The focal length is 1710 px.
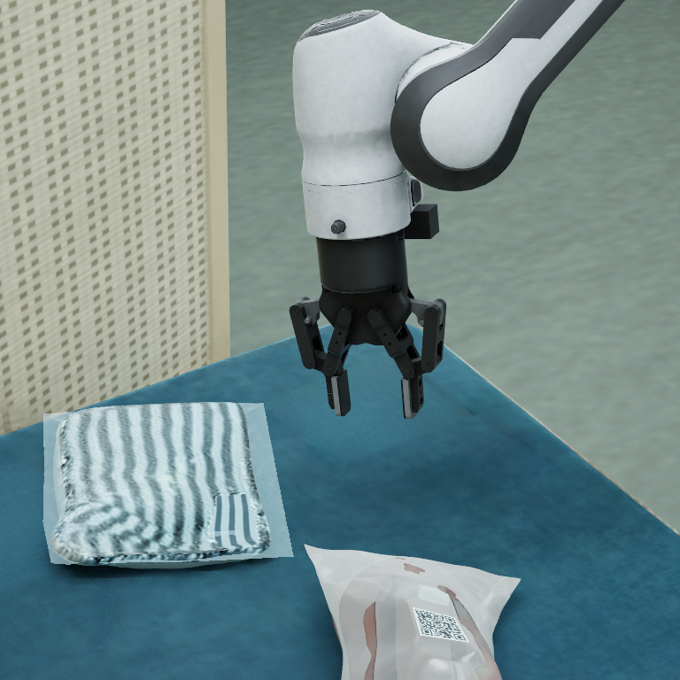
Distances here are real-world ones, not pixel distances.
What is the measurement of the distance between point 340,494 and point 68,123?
0.548 m

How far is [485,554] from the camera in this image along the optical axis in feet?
5.176

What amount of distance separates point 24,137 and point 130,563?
0.536 meters

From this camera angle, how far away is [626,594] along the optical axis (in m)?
1.536

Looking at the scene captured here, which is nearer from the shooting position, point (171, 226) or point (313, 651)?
point (313, 651)

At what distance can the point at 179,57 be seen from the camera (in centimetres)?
202.7

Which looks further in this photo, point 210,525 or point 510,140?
point 210,525

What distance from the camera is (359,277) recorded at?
142.6cm

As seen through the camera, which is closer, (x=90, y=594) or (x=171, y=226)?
(x=90, y=594)

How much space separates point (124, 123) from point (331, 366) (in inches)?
23.97

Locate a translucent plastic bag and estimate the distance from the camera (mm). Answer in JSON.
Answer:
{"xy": [433, 646], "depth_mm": 1328}

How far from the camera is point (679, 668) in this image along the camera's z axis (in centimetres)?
145.9

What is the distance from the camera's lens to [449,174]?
131.2cm

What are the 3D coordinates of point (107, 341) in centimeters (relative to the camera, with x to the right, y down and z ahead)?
(-28.4, 0.2, 209.0)

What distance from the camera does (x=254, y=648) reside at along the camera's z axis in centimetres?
146.7

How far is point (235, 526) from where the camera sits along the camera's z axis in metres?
1.575

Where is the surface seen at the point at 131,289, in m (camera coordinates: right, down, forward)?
(-0.256, -0.061, 2.098)

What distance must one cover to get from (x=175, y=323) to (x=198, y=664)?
0.820 m
